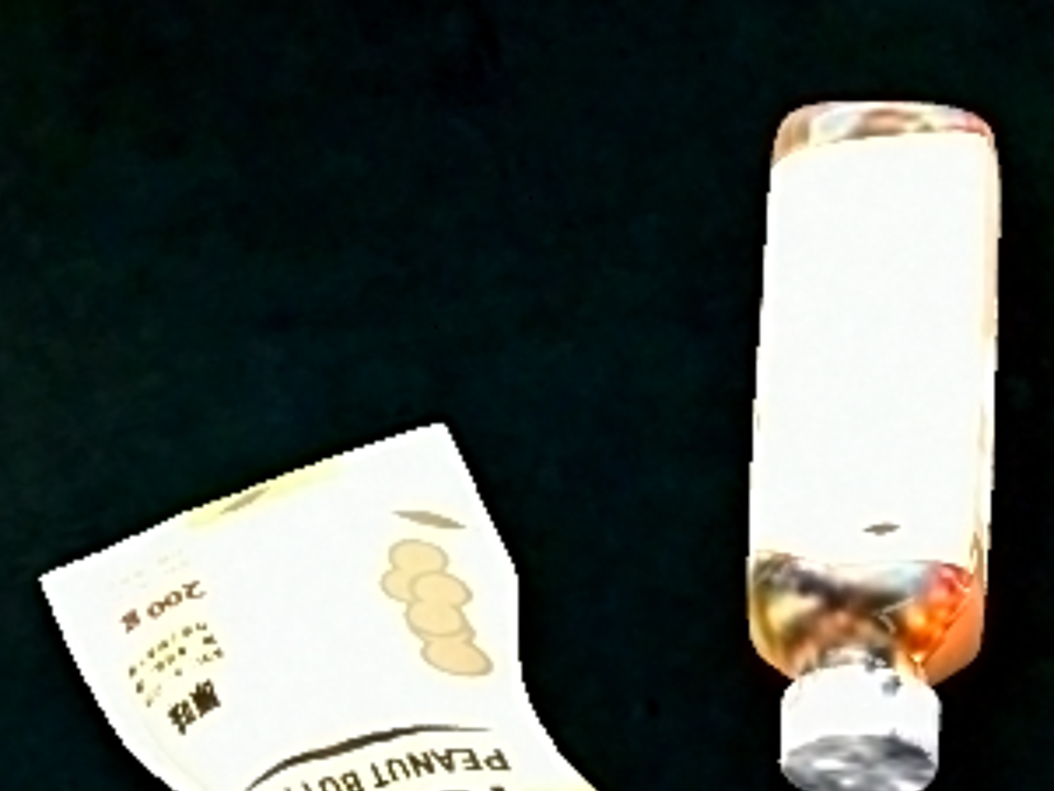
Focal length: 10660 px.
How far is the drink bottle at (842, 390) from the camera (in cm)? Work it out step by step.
Actual size ≈ 6.0 cm
Endpoints: (757, 387), (994, 398)
Size in pixels = √((994 - 757)² + (398 - 387)²) = 237 px
Distance = focal length · actual size / size in pixels = 10660 · 6.0 / 237 = 269.9 cm
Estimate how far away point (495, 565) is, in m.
2.738
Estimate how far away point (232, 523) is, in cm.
273.7
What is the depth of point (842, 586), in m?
2.682
